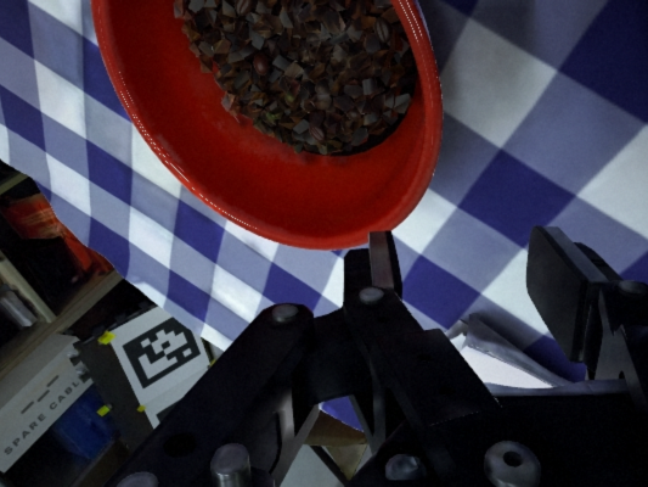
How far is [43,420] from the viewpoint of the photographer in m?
1.394

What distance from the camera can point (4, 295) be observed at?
1.504 m

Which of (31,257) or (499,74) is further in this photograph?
(31,257)

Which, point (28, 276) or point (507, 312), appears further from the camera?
point (28, 276)

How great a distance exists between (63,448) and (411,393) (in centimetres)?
180.6

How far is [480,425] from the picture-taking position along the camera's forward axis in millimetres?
76

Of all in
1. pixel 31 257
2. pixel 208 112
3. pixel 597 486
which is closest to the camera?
pixel 597 486

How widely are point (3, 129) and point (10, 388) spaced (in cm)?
111.4

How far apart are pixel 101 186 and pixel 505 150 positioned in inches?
12.53

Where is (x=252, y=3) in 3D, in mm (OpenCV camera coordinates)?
(-31, -104, 251)

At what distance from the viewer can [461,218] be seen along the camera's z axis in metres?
0.297

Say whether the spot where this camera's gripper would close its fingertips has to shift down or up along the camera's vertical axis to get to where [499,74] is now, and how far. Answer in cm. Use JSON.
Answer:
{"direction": "up", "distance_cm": 7.4}

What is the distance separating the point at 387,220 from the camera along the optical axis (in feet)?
0.800

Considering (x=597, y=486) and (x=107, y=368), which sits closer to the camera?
(x=597, y=486)

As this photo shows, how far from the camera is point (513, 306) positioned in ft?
1.039

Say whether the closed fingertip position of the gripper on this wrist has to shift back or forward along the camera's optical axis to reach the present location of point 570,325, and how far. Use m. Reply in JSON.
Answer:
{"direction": "back", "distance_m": 0.034}

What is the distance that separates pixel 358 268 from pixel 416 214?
0.553ft

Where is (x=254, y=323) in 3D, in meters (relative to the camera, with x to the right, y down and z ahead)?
(-0.014, 0.016, 0.116)

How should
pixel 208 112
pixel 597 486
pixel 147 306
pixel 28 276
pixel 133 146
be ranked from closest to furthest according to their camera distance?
pixel 597 486
pixel 208 112
pixel 133 146
pixel 147 306
pixel 28 276

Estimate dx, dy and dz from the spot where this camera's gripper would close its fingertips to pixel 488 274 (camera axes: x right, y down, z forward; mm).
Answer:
(49, 13, 142)

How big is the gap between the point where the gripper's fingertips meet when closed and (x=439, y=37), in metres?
0.117

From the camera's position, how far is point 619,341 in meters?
0.101

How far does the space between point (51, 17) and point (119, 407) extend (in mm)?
1393

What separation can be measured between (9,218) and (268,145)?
144.3 centimetres

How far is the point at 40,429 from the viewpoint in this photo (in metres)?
1.390

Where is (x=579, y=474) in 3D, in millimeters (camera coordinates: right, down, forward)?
(35, 32, 79)

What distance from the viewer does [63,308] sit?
159.2cm
